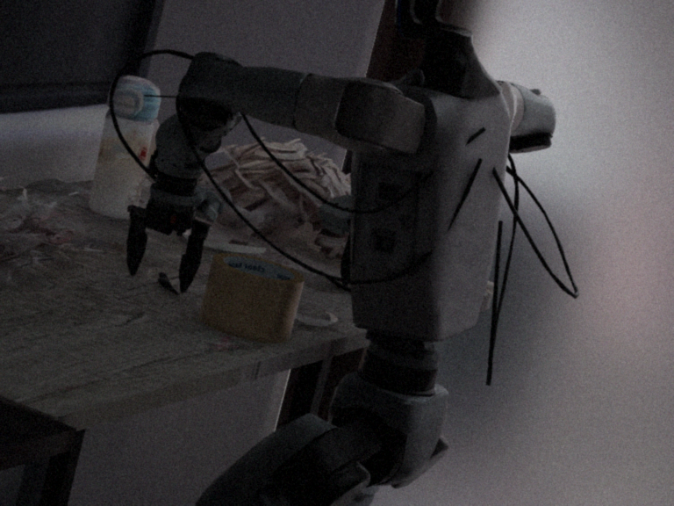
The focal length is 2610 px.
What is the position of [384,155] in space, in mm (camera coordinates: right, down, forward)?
(54, -108, 2923)

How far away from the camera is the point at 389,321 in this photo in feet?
9.789

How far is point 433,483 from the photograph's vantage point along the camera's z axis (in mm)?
4384

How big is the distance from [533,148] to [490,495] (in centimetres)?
118.1

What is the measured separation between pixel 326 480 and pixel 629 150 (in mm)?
1412

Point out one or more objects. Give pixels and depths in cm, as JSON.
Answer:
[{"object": "white strip", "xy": [217, 245], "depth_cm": 344.5}]

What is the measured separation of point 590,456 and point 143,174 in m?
1.109

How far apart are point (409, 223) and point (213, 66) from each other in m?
0.281

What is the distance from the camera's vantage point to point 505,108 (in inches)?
119.17

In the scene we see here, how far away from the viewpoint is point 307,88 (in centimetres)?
286.8

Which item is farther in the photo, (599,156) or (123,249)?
(599,156)

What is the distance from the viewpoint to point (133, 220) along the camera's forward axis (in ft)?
10.316

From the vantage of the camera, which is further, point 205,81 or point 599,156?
point 599,156

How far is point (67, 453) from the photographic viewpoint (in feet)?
12.534

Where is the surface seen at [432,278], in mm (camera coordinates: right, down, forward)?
(107, 28, 2932)

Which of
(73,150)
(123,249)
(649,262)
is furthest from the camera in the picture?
(649,262)

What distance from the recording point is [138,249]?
124.43 inches

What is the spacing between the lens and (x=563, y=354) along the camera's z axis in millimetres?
4267
